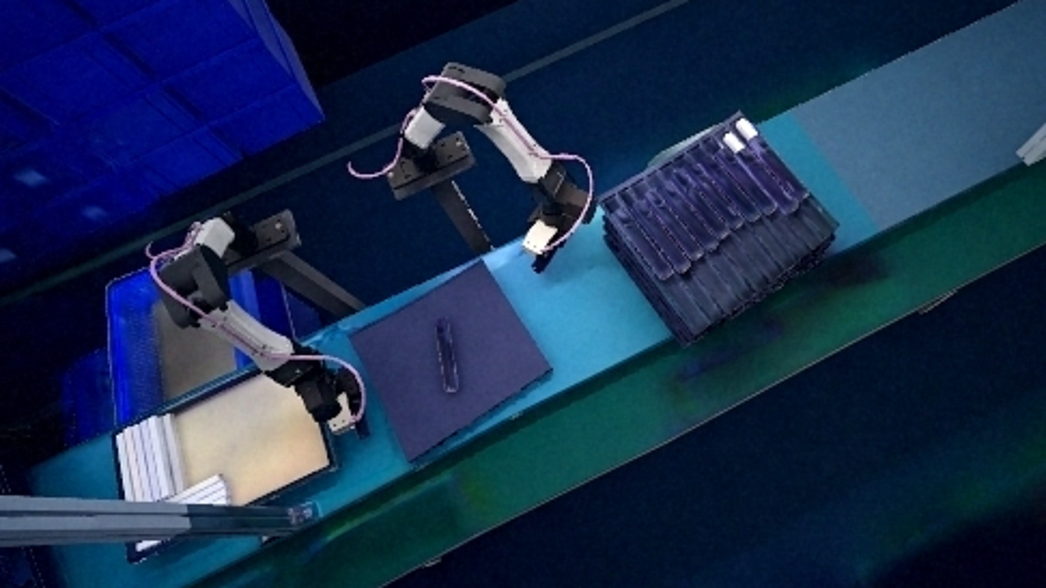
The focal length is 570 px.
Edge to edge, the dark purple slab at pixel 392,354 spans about 0.4 meters.
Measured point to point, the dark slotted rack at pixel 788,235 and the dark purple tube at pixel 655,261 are 0.3 meters apart.
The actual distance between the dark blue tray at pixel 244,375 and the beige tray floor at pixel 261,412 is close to 0.1 meters.
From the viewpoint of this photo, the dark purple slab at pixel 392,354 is 1.4 meters away.
